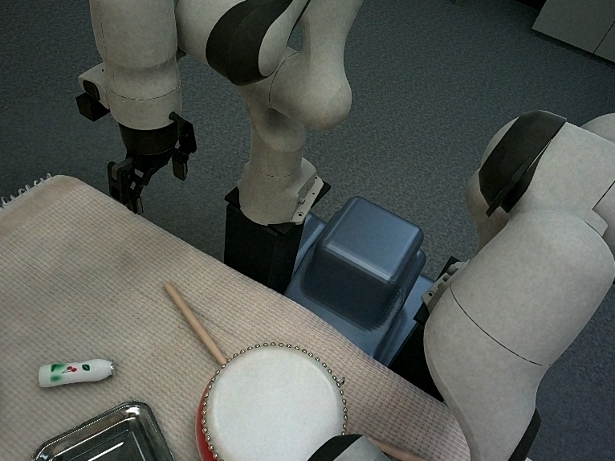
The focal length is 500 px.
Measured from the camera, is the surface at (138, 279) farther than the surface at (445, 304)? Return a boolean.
True

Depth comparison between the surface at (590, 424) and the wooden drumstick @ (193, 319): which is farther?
surface at (590, 424)

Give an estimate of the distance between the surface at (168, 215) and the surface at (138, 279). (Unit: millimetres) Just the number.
1088

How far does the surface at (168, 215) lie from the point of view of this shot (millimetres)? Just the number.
2050

